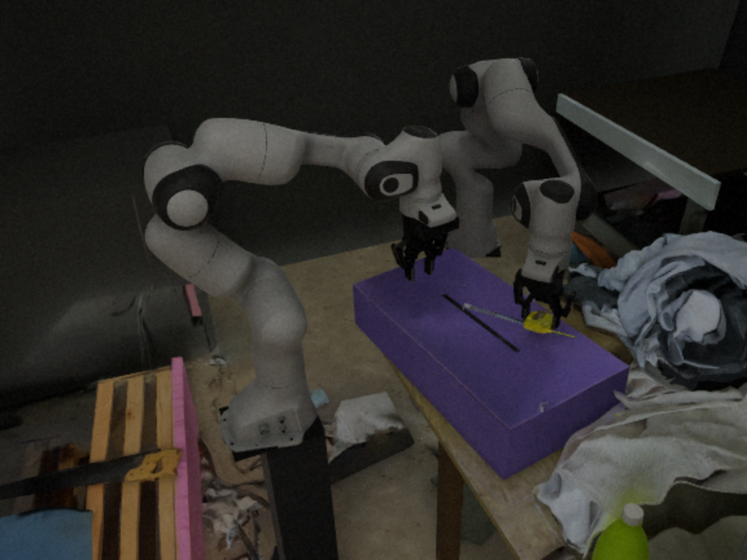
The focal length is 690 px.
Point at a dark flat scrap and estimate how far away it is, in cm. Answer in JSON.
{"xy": [381, 451], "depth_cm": 241.4}
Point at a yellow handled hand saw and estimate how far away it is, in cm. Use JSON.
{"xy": [129, 466], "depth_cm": 202.0}
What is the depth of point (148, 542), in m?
2.16
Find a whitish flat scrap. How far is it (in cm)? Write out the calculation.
Position in the image: (372, 416)
Edge pixels: (332, 428), (395, 407)
Span in the image = √((395 - 332)² + (428 - 407)²) = 66 px
Actual span ≈ 24.9 cm
Distance from the camera = focal length · actual span / span in the image = 690 · 24.9 / 66 = 260.3 cm
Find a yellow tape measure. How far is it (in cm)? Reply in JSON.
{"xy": [544, 323], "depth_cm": 156.0}
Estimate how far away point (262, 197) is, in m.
3.27
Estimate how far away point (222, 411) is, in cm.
163.4
